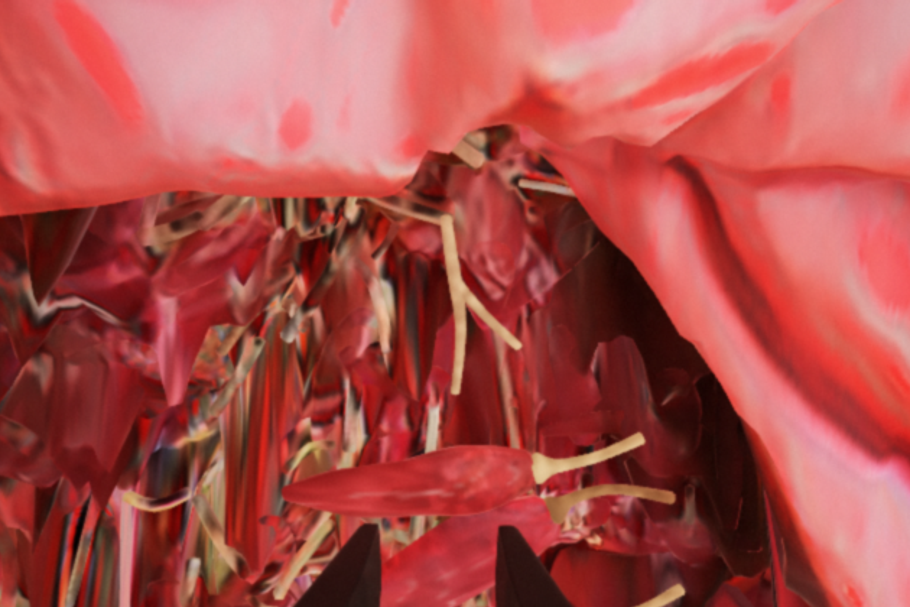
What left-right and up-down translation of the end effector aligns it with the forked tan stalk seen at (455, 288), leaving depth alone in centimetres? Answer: Approximately 0.3 cm to the right and 1.4 cm up.
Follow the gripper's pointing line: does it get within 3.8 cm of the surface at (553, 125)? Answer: Nope.
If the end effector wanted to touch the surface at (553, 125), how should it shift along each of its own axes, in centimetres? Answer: Measured from the fingertips in the gripper's own frame, the surface at (553, 125) lies 2.2 cm to the right, 6.8 cm up and 4.2 cm forward.
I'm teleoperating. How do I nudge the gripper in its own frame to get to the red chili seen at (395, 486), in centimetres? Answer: The hand-frame displacement from the fingertips to the red chili seen at (395, 486) is 1.7 cm to the left, 4.5 cm down and 7.3 cm forward.
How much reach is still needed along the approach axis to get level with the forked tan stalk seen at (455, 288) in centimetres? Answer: Around 9.8 cm to go.
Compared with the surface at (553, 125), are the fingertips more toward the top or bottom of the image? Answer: The fingertips are nearer the bottom of the image than the surface at (553, 125).
